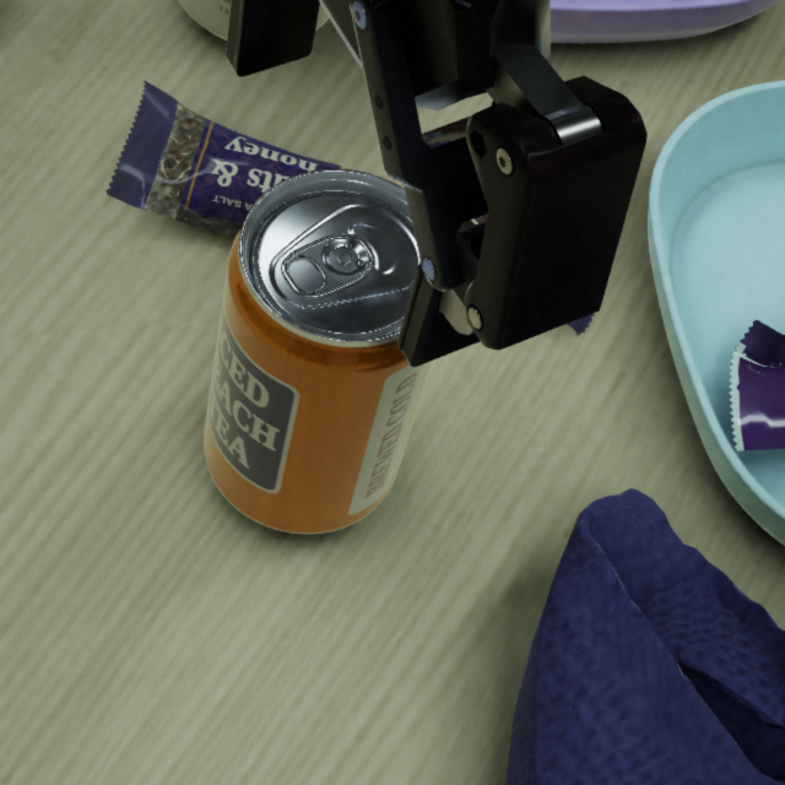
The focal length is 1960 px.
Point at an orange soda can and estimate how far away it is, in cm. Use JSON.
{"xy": [308, 378], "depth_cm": 49.0}
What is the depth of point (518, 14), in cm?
37.9
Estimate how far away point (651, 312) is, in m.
0.629
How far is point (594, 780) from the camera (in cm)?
48.3
